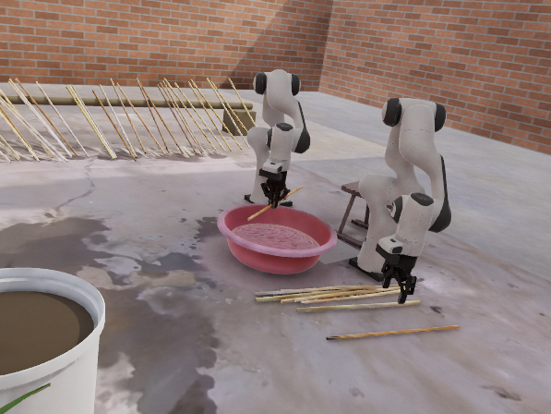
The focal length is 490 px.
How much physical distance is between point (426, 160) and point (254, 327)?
0.770 m

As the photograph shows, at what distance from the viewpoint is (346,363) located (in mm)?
1473

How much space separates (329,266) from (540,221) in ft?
5.550

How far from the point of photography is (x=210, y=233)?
2206mm

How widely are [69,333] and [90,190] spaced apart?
5.902 feet

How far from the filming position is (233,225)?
6.973ft

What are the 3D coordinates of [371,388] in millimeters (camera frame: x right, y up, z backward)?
(267, -506, -1385)

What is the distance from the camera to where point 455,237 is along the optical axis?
8.497ft

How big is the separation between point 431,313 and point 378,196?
1.557 ft

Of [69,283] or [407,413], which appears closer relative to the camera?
[69,283]

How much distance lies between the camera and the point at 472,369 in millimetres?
1541

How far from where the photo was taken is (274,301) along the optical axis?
1.739 metres

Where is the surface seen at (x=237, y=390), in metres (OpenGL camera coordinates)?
(-0.101, -0.485, -1.295)

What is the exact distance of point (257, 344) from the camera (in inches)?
58.85

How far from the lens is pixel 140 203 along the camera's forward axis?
241.8cm

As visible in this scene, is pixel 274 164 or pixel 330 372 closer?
pixel 330 372

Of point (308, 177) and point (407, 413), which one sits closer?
point (407, 413)
